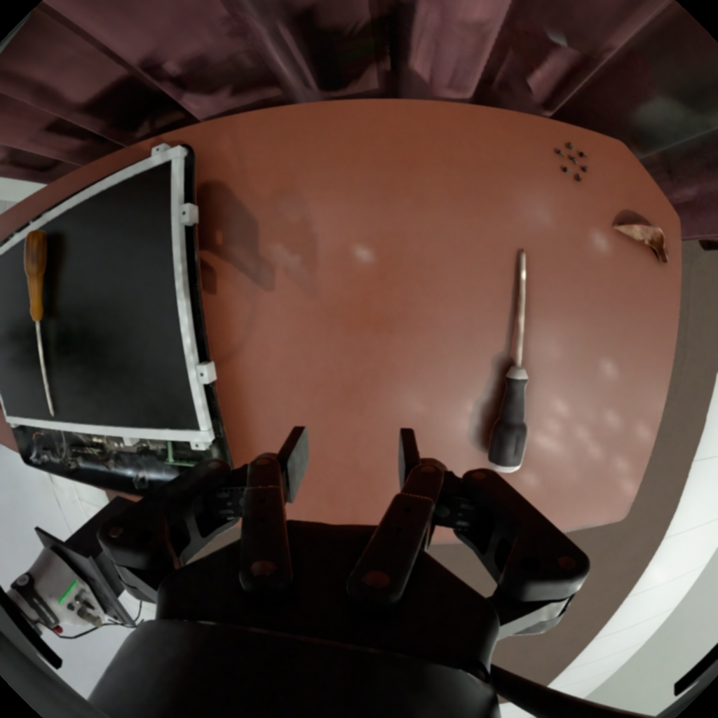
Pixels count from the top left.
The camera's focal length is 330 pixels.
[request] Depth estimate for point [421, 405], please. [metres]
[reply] About 0.278 meters
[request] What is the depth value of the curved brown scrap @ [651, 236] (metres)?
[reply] About 0.208 meters
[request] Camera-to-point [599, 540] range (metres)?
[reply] About 0.827 meters
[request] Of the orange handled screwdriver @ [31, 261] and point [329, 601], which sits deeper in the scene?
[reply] The orange handled screwdriver @ [31, 261]
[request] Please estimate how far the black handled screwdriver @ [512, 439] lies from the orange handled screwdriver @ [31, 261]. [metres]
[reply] About 0.503 meters
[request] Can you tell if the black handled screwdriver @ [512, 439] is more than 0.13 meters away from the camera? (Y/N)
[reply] Y
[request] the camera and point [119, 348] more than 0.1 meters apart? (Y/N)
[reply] Y
